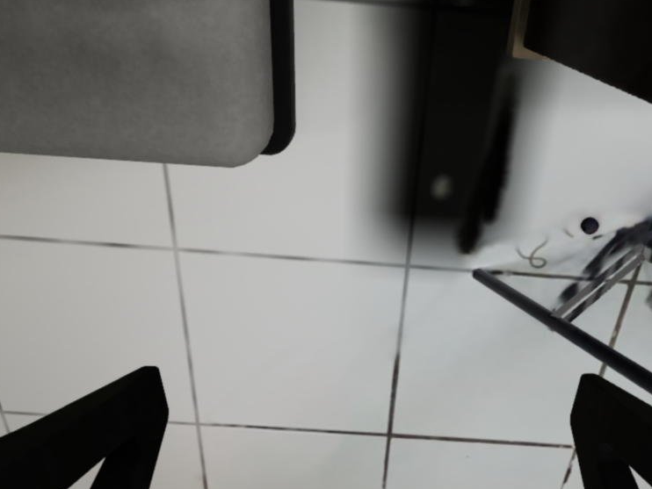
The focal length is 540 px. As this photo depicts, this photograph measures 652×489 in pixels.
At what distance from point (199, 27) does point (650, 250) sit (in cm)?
51.9

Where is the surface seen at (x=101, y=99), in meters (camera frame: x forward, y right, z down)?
(0.456, -0.172, -0.110)

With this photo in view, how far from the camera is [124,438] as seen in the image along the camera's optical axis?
101 mm

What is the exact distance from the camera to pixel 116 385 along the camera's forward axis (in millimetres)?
103

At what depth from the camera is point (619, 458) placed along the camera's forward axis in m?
0.096

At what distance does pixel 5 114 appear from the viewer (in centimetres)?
47.1

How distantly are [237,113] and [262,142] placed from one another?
37mm

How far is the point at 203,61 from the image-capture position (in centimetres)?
43.4

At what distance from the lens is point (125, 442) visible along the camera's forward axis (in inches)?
4.18

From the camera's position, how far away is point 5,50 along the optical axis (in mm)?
449

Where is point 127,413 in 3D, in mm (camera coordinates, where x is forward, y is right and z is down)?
(102, -36, 32)

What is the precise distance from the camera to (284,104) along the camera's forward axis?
1.755 ft

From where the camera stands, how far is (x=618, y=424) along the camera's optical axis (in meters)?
0.089

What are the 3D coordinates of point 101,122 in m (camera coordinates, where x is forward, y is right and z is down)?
(0.464, -0.175, -0.094)
